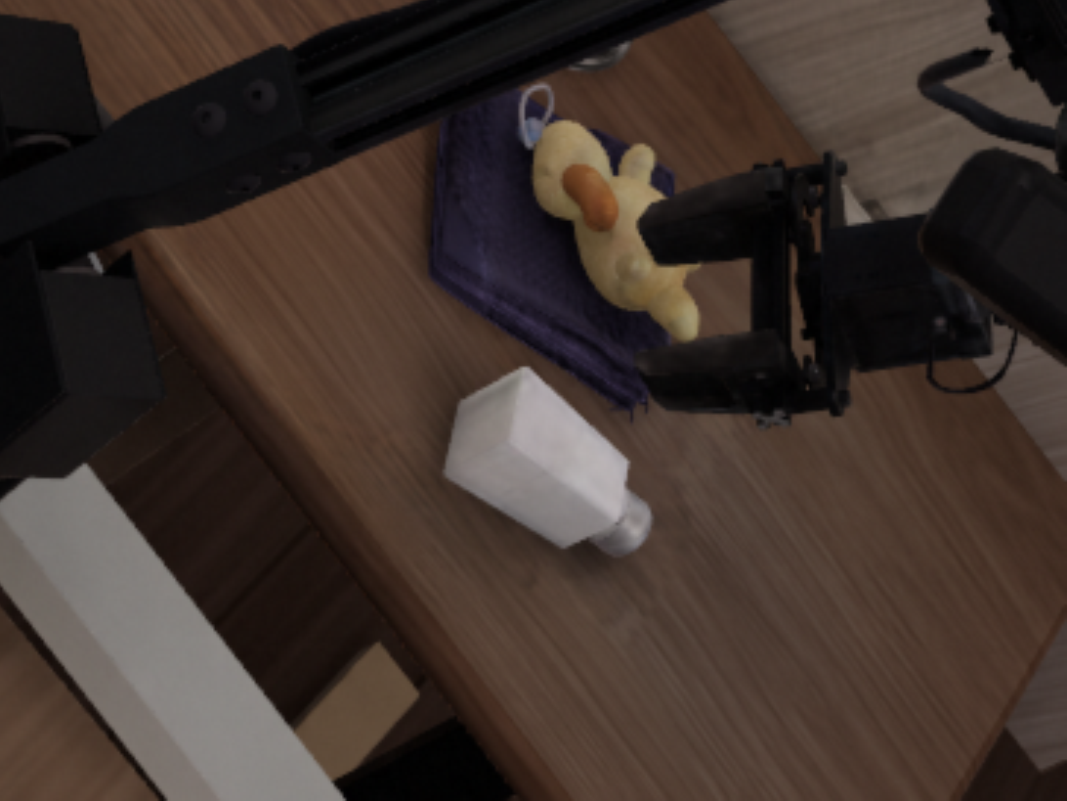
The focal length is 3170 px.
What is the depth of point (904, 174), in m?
1.27
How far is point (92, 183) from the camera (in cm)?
77.7
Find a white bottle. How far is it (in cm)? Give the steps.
Position in the image: (529, 453)
Opposite edges: (462, 399), (629, 554)
Apparent span = √((629 - 462)² + (554 - 399)²) = 228 px
Actual span ≈ 7.8 cm
Distance from the camera = focal length · actual span / apparent span = 3170 · 7.8 / 228 = 108.4 cm
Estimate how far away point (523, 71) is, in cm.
75.8
